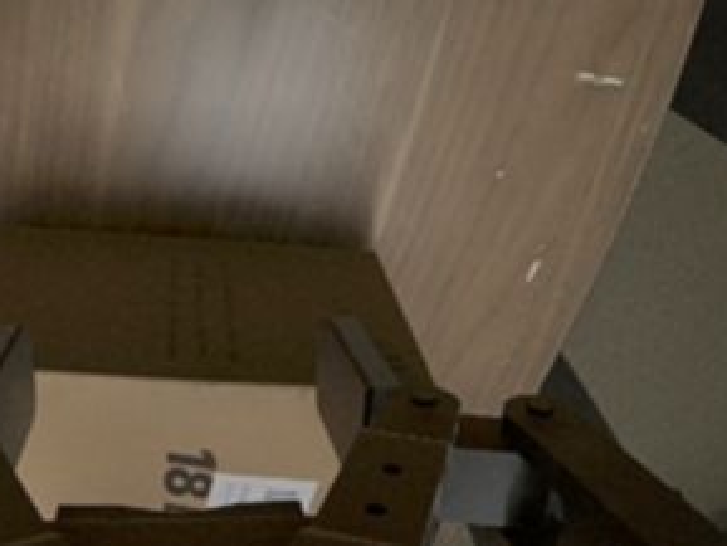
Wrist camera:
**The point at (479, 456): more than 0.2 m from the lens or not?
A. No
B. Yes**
A.

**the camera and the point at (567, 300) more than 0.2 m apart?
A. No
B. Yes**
B.

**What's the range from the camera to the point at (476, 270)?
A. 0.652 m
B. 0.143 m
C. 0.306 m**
C.

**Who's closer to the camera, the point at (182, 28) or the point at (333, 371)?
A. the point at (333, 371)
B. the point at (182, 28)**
A.

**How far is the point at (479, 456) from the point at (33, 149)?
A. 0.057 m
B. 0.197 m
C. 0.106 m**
B.

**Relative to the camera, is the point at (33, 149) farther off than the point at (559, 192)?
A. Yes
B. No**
B.

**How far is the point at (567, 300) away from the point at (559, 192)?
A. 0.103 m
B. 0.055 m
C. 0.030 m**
B.

